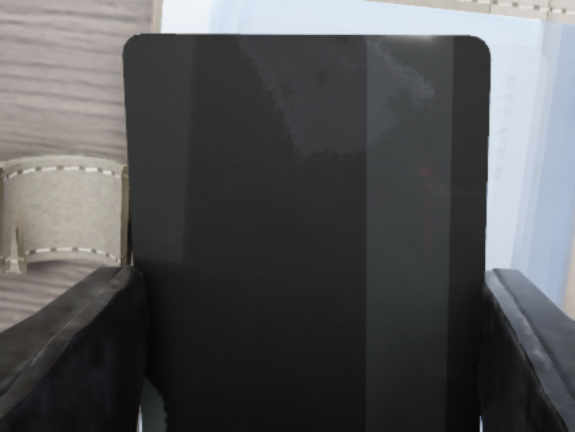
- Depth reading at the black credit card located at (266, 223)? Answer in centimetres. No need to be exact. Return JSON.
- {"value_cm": 14}
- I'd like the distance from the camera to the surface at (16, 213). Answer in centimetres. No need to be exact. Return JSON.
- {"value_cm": 18}
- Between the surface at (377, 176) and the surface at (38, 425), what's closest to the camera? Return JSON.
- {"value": "surface at (38, 425)"}
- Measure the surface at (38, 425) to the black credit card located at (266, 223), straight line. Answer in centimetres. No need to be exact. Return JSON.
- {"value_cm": 5}
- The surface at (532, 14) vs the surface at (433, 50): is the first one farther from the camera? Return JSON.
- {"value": true}
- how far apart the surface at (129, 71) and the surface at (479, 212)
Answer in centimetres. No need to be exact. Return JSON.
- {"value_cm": 6}
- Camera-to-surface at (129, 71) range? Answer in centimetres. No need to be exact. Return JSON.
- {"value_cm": 14}
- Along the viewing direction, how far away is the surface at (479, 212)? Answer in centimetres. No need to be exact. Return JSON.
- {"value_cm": 14}
